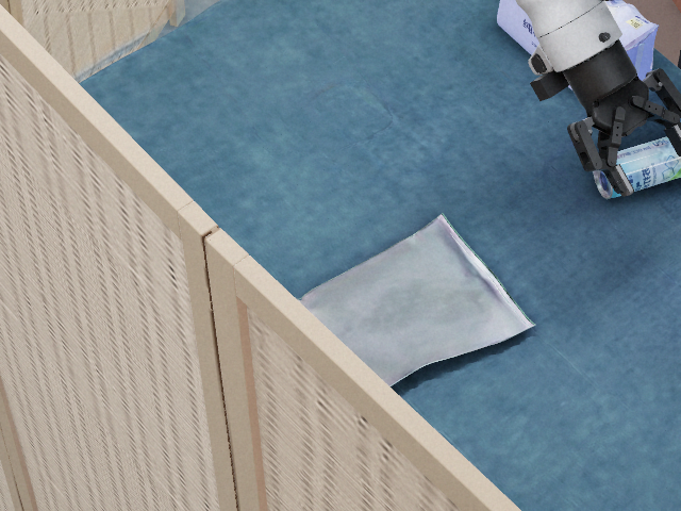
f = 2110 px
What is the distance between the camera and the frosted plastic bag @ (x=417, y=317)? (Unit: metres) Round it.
2.5 m
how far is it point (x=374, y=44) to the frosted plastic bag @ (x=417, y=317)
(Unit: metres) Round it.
0.5 m
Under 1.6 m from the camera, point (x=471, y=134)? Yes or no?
no
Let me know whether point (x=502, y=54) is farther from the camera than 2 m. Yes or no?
yes
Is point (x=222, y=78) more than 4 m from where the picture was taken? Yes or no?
no
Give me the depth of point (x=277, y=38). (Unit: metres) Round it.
2.9 m
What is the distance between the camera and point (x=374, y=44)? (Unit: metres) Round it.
2.8 m
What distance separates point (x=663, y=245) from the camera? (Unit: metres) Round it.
2.7 m
